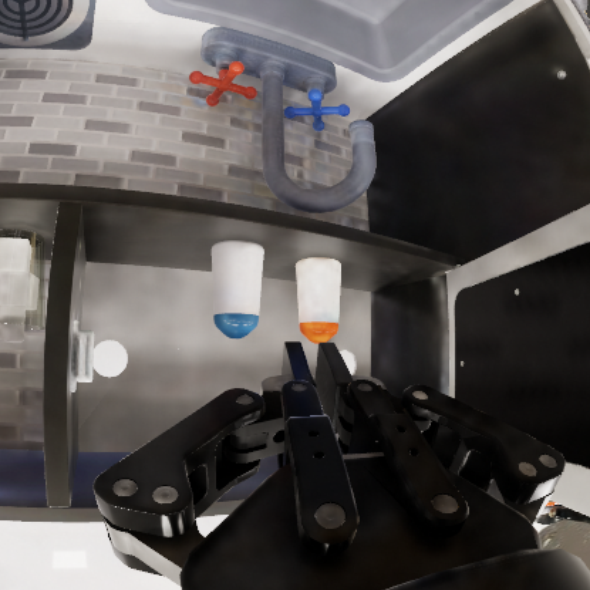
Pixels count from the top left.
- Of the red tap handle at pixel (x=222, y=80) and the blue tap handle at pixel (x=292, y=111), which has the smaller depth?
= red tap handle
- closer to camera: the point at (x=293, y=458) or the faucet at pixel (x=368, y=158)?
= point at (x=293, y=458)
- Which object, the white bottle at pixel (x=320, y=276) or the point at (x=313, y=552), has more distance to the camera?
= white bottle at pixel (x=320, y=276)
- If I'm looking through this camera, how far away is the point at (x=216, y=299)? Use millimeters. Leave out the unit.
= 240
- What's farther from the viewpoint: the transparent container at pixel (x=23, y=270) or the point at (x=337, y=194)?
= point at (x=337, y=194)
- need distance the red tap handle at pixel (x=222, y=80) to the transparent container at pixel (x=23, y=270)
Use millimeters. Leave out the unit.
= 215
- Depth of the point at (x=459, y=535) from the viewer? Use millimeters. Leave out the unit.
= 68
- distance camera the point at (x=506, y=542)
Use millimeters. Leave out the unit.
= 66
